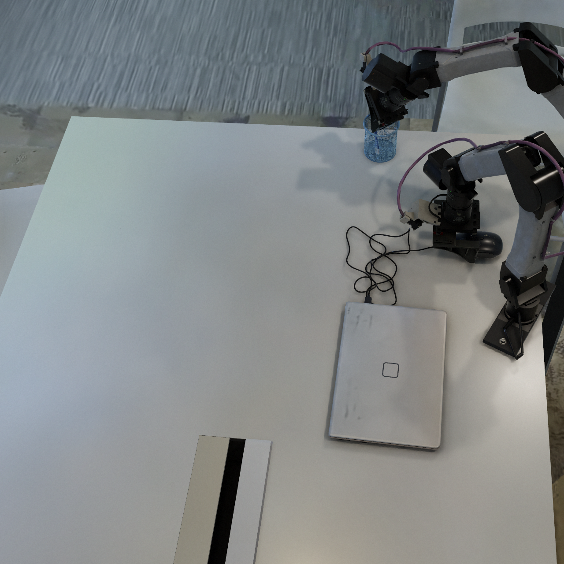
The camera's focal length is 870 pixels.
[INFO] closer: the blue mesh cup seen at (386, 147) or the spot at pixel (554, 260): The blue mesh cup seen at (386, 147)
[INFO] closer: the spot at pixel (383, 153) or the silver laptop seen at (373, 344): The silver laptop seen at (373, 344)
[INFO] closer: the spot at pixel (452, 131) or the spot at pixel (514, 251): The spot at pixel (514, 251)
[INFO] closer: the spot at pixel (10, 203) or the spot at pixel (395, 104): The spot at pixel (395, 104)
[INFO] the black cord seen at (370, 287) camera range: 1.93 meters
